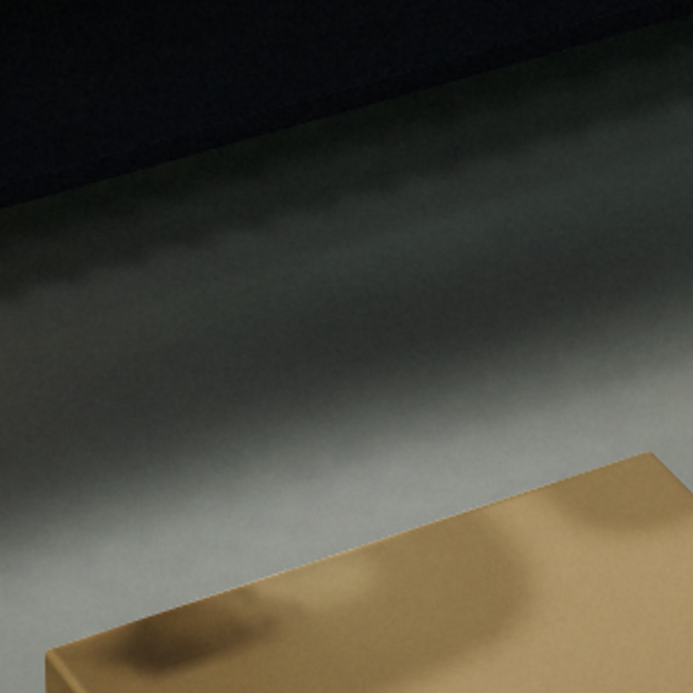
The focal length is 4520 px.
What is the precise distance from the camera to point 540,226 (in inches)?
124.36

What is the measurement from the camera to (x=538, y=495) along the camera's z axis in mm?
2365

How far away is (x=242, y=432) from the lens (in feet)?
9.707

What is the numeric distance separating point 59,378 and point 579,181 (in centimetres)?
43.0

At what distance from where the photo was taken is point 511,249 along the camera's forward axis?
3.135 m

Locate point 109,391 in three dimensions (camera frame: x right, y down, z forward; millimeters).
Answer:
(-156, 30, 2993)

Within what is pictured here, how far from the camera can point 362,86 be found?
306.4cm

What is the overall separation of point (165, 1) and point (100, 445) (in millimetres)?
365

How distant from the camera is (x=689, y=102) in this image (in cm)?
329.2

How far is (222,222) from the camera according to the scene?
315.6 centimetres

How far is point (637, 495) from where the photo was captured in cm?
236.7

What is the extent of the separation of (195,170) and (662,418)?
0.426 m

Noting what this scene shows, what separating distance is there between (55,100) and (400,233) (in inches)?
10.67

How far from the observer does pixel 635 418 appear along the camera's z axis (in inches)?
117.26

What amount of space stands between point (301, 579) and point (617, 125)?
1.024 meters

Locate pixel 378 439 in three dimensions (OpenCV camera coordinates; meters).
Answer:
(0.021, 0.060, 2.955)

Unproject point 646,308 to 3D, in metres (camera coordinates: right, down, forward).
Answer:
(0.205, -0.026, 3.081)
